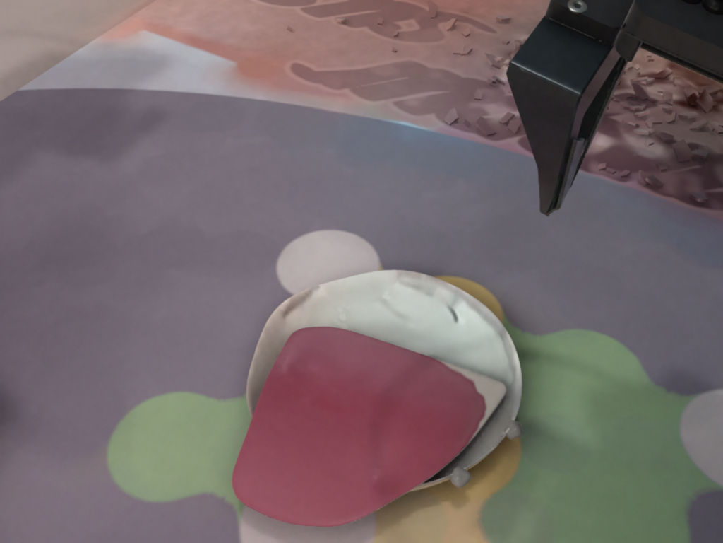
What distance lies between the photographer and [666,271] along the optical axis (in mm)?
514

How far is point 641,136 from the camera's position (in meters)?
0.62

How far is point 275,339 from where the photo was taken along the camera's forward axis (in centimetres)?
46.0

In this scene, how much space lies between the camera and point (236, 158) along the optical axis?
605mm

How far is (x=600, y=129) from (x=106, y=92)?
0.42 meters

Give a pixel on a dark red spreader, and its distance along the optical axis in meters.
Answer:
[317, 421], 0.408 meters

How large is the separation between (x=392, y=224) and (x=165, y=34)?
34.3 centimetres

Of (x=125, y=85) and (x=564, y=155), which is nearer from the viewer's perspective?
(x=564, y=155)

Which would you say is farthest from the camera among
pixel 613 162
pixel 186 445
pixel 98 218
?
pixel 613 162

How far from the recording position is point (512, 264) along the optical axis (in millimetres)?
520

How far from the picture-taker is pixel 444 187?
0.58 meters

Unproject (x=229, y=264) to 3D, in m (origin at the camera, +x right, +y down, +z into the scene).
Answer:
(-0.089, -0.005, 0.524)

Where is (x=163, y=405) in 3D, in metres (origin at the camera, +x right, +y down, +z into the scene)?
(-0.113, 0.077, 0.444)

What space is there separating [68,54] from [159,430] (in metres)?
0.44

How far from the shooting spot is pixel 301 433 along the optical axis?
0.40 metres

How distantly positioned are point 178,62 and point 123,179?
0.553 ft

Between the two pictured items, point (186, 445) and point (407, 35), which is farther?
point (407, 35)

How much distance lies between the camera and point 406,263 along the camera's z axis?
0.52m
